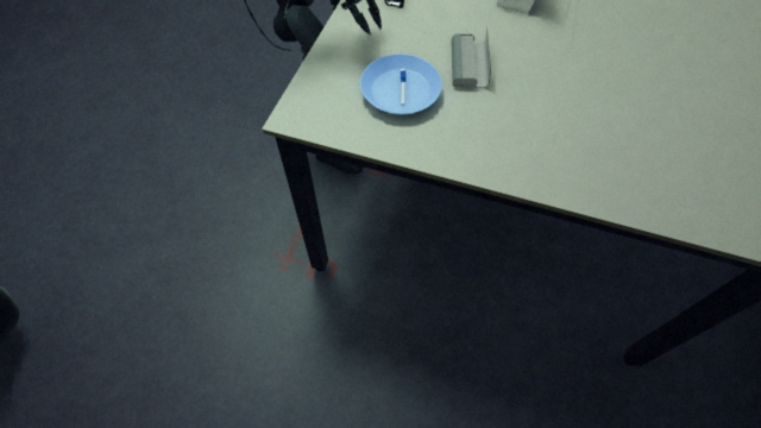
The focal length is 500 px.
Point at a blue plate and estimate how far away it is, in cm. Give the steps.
Position in the image: (422, 88)
Endpoints: (360, 83), (442, 83)
Span in the image = 442 − 360 = 82 px
Actual span ≈ 18.7 cm
Distance from the camera = focal length × actual span ÷ span in the image = 500 × 18.7 ÷ 82 = 114.0 cm
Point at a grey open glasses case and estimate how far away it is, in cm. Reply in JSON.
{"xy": [463, 46], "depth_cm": 121.8}
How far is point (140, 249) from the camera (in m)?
1.838
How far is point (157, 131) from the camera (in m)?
2.116
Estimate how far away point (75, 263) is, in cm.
180.9
